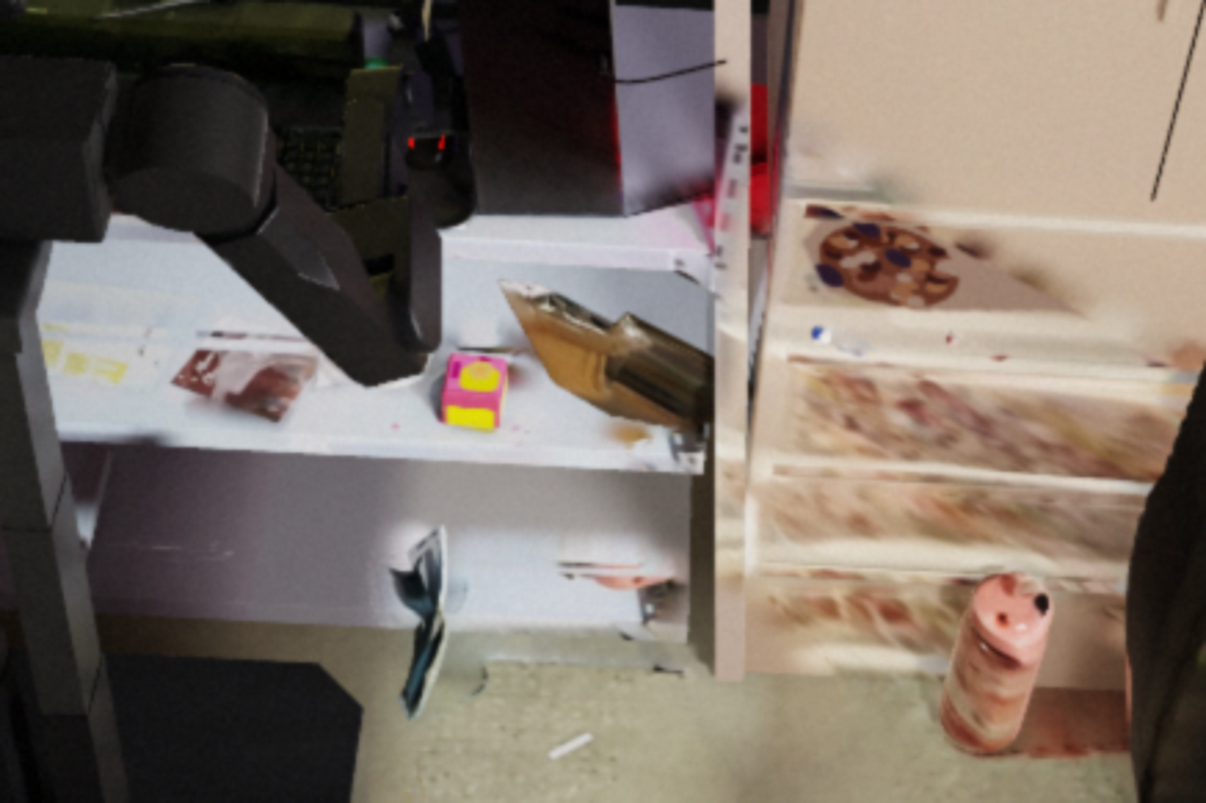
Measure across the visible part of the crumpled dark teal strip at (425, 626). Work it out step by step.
Actual span ≈ 24.1 cm
Opposite edges: (420, 714), (431, 530)
Span in the image = √((431 - 420)² + (714 - 530)²) = 184 px
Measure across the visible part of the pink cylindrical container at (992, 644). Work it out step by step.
Actual span ≈ 11.3 cm
Opposite edges: (952, 648), (1037, 672)
Span in the image = √((1037 - 952)² + (672 - 648)²) = 88 px
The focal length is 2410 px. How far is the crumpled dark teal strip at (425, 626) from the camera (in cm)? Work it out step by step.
Distance from the camera = focal length · actual span / span in the image = 2410 · 24.1 / 184 = 315.7 cm
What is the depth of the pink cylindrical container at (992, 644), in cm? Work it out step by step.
Distance from the camera = focal length · actual span / span in the image = 2410 · 11.3 / 88 = 309.5 cm
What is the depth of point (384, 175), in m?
2.483
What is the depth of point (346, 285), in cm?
225.3
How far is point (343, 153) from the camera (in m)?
2.501
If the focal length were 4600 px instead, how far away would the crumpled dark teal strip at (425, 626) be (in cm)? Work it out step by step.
Distance from the camera = focal length · actual span / span in the image = 4600 · 24.1 / 184 = 602.5 cm
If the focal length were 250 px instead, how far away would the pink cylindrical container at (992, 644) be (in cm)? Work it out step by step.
Distance from the camera = focal length · actual span / span in the image = 250 · 11.3 / 88 = 32.1 cm
